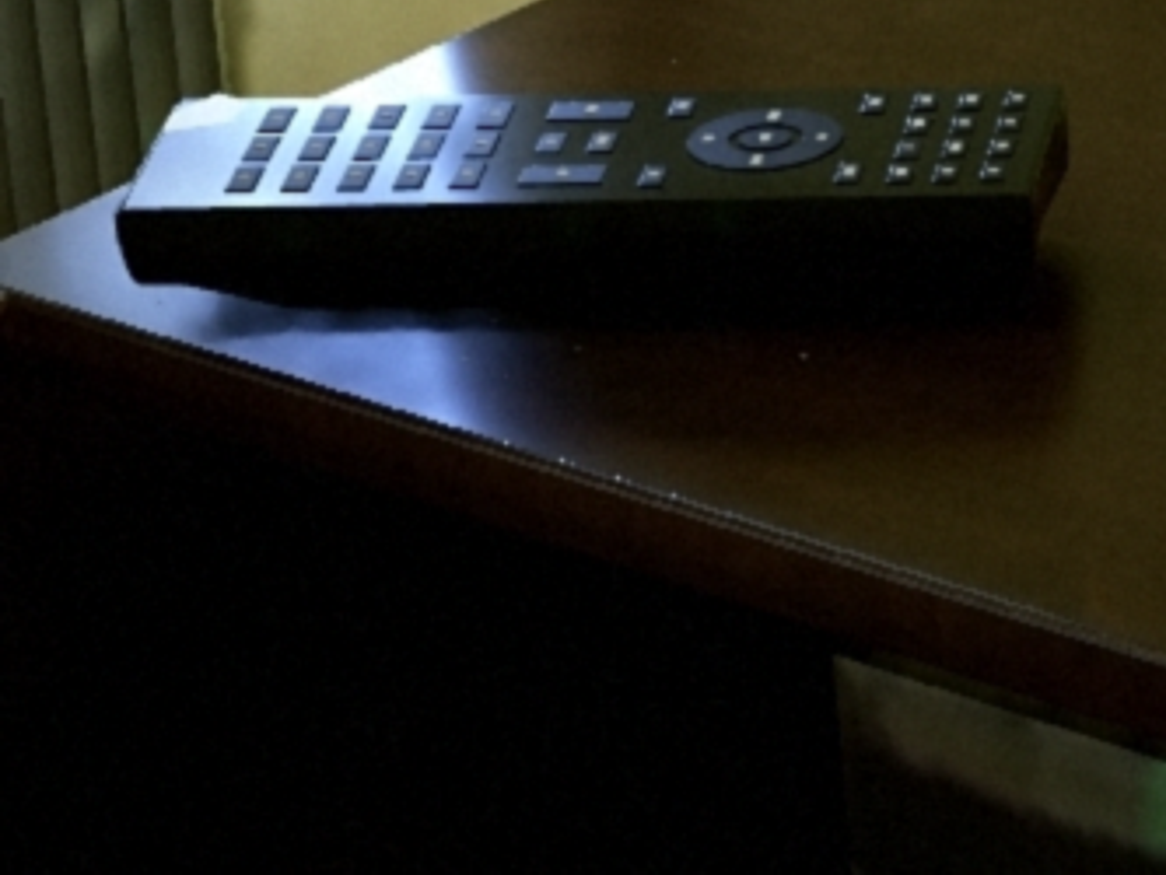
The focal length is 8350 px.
(1) Longest visible extent of the black remote control?
A) 0.24m
B) 0.16m
C) 0.08m
D) 0.11m
Solution: B
(2) depth from camera for the black remote control
A) 0.70m
B) 1.44m
Solution: B
